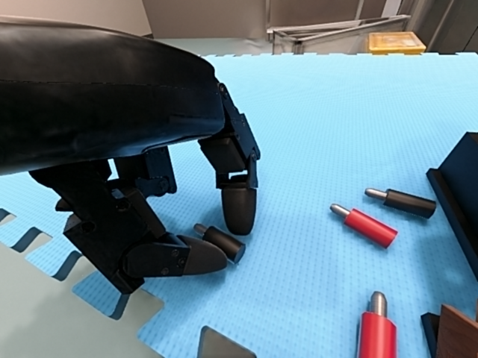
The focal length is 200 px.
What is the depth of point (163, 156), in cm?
13.5
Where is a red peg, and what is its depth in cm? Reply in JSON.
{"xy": [381, 338], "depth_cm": 8.4}
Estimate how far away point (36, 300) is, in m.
0.456
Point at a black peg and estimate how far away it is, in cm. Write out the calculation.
Position in the image: (422, 207)
Edge pixels: (397, 209), (402, 192)
Size in the image = sqrt((402 - 397)**2 + (209 - 192)**2) = 18 px
Physical size ~ 1.3 cm
Depth = focal length * physical size / size in the image = 200 * 1.3 / 18 = 14.4 cm
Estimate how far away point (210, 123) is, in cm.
8.5
